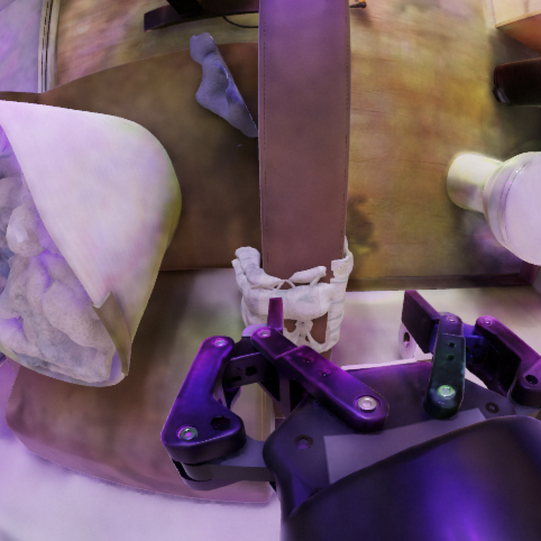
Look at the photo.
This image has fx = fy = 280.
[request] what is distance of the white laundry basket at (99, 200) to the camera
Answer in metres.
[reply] 0.283 m
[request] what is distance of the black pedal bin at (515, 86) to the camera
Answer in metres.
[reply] 0.627 m
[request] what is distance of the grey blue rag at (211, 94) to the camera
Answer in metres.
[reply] 0.428 m
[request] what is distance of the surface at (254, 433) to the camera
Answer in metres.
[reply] 0.359 m
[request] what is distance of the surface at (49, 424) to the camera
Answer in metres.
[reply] 0.340 m
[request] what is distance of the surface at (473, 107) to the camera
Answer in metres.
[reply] 0.800 m
